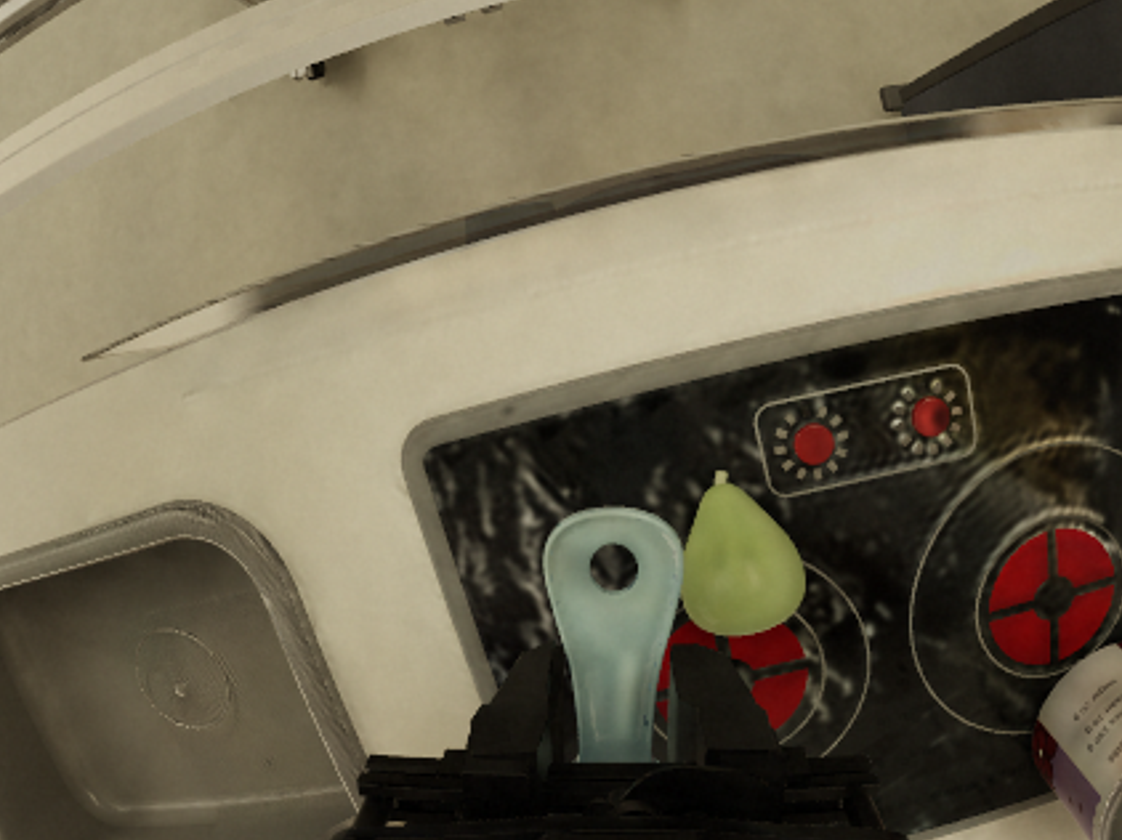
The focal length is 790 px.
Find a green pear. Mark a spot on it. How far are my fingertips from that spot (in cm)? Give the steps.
Where the fingertips would meet: pixel (615, 685), depth: about 18.3 cm
Green pear: pixel (759, 588), depth: about 20.0 cm
Ahead = object depth - fingertip depth = 20.0 - 18.3 = 1.7 cm
Right of the fingertips: about 3.7 cm
Down from the fingertips: about -2.1 cm
Distance = sqrt(ahead^2 + right^2 + down^2) = sqrt(1.7^2 + 3.7^2 + (-2.1)^2) = 4.6 cm
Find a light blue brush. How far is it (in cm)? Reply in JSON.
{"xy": [612, 697], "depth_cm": 17.9}
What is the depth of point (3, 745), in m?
0.31
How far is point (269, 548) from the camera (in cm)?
23.9
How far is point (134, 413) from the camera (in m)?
0.23
